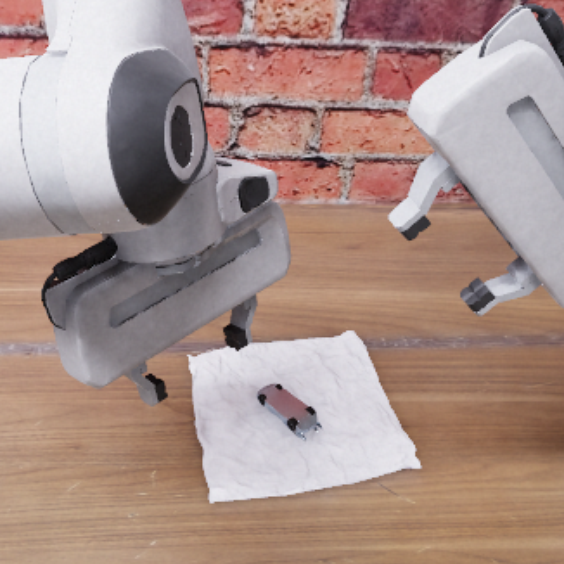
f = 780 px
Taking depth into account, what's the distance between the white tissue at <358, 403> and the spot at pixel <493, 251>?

33.1 cm

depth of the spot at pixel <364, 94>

97.7 cm

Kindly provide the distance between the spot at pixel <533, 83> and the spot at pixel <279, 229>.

22.5 cm

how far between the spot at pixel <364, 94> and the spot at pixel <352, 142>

6.2 cm

